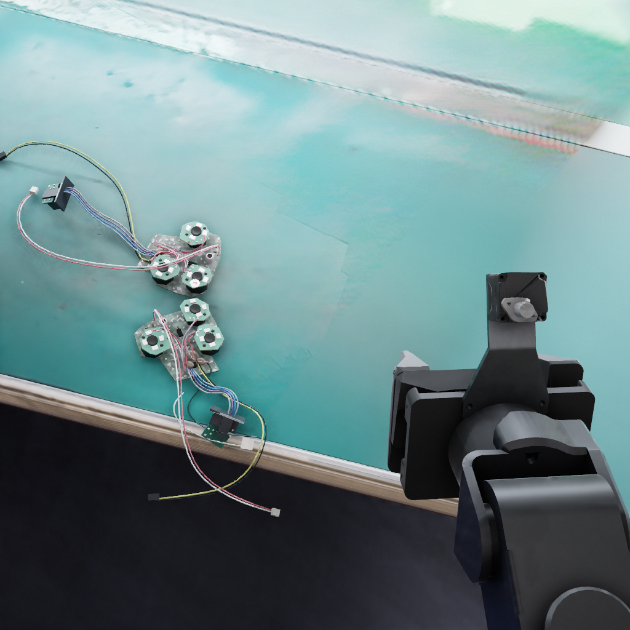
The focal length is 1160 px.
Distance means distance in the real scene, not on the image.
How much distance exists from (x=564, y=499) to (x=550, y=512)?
10mm

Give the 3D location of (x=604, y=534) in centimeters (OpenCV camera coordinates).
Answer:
(13.4, 10.2, 53.5)

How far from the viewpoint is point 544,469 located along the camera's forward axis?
22.93 inches

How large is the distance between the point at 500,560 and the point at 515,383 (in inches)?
4.32

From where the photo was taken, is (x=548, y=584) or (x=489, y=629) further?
(x=489, y=629)

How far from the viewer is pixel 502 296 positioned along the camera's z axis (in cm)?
58.1

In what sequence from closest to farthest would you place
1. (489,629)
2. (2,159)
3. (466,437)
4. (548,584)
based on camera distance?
(548,584) → (489,629) → (466,437) → (2,159)

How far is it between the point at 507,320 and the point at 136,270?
0.311 metres

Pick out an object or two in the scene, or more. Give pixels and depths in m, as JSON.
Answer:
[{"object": "wired electronic component", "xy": [2, 154], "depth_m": 0.856}]

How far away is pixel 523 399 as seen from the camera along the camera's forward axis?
618 mm

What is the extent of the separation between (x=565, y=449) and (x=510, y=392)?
4.9cm

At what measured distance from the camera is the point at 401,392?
0.631m

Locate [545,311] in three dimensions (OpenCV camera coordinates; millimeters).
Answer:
(116, -2, 584)

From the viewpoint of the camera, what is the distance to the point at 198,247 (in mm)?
835

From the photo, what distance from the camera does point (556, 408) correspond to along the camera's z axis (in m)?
0.627

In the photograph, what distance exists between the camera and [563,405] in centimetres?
62.7

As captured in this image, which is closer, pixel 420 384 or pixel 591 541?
pixel 591 541

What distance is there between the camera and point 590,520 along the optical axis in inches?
21.18
